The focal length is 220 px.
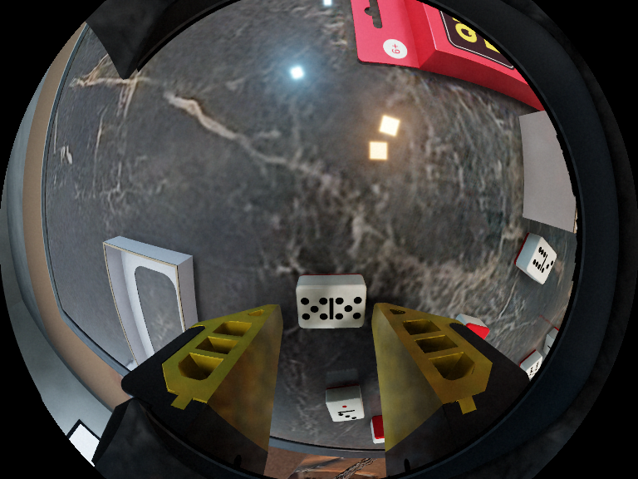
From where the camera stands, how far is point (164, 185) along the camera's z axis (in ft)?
0.30

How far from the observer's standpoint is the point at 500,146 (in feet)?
0.26

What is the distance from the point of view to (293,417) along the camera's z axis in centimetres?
13.3

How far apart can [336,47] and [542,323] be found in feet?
0.80

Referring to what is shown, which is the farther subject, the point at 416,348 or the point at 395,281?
the point at 395,281

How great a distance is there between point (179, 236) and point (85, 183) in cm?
10.3

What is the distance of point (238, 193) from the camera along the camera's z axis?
0.09m

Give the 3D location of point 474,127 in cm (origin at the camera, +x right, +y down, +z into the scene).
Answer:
(7.5, -5.4, 7.8)

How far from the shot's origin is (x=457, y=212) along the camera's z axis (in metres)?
0.09

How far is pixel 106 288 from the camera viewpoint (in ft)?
0.36

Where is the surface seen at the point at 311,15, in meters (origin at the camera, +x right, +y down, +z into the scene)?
(-0.004, -0.107, 0.067)

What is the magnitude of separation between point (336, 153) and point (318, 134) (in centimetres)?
1.1

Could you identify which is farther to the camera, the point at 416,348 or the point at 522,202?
the point at 522,202

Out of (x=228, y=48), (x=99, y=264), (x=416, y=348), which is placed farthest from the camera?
(x=99, y=264)

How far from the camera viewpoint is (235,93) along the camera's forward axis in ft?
0.26

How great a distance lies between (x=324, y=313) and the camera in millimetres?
90

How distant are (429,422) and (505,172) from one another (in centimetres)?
11.6
